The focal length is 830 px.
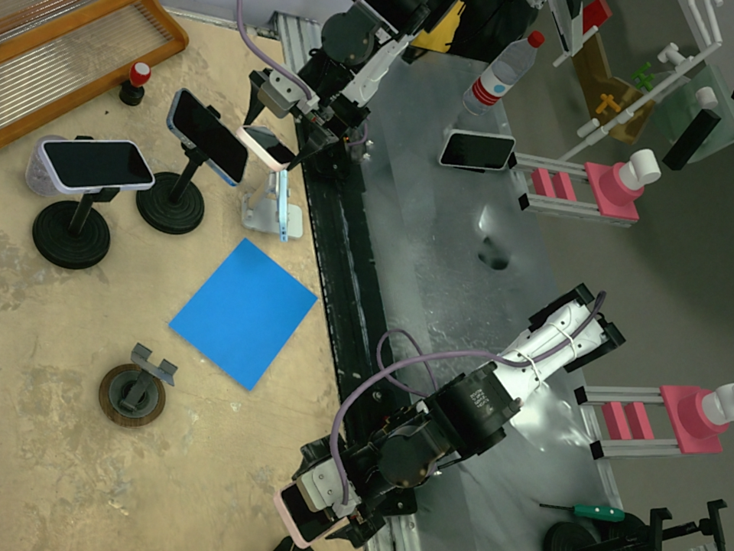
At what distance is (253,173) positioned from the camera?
1.463 m

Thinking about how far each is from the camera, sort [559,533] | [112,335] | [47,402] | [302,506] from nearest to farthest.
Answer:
[302,506]
[47,402]
[112,335]
[559,533]

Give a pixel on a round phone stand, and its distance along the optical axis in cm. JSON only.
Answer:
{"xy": [131, 394], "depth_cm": 113.3}

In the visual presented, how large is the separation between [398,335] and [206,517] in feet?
1.549

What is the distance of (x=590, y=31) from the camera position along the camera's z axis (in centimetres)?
253.0

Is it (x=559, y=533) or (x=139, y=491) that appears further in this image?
(x=559, y=533)

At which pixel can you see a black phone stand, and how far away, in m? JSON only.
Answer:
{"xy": [163, 213], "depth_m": 1.309}

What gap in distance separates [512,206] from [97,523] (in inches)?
41.58

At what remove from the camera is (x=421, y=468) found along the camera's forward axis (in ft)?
2.878

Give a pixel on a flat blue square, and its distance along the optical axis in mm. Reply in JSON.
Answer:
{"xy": [254, 287], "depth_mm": 1352}

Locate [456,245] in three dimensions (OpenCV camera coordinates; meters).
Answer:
(0.172, -0.058, 1.619)

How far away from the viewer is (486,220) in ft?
5.560

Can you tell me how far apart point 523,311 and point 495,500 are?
39.5 centimetres

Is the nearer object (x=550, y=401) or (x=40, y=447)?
(x=40, y=447)

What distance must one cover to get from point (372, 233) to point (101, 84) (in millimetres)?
536

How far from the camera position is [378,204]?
1.568 meters

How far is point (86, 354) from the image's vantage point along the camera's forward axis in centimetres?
116.1

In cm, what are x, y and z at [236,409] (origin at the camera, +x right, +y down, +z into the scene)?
(-19.5, 20.0, 123.9)

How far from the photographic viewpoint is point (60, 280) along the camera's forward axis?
1.193 meters

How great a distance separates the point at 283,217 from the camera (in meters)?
1.306
